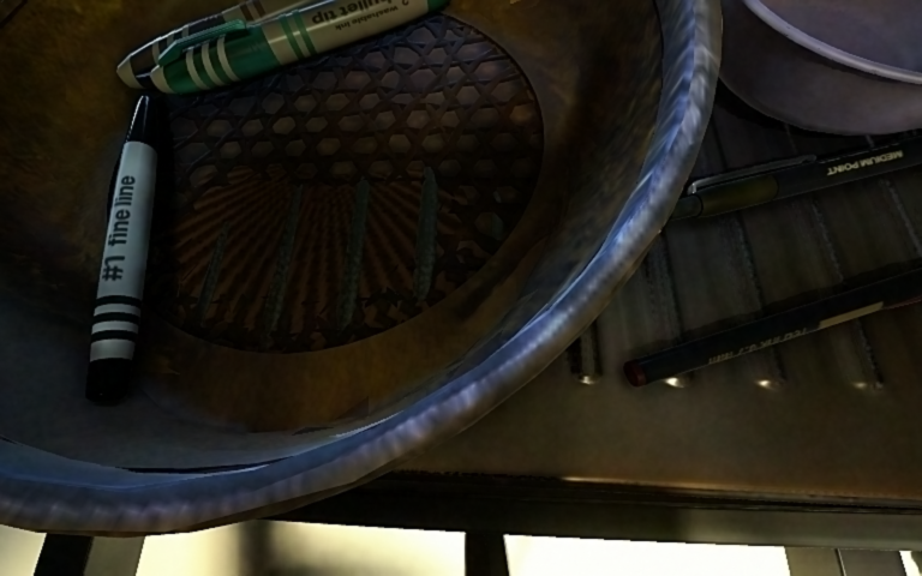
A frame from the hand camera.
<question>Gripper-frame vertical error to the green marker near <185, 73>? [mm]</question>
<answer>177 up</answer>
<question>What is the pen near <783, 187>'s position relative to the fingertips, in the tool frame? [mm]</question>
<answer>107 right; 122 up; 16 forward</answer>
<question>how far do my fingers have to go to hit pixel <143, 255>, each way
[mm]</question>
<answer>123 left; 98 up; 16 forward</answer>
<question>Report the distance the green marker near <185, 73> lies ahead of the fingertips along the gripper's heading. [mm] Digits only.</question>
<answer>45</answer>
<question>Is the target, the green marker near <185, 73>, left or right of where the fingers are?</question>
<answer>left</answer>
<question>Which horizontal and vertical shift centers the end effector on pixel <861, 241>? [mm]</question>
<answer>135 right; 102 up</answer>
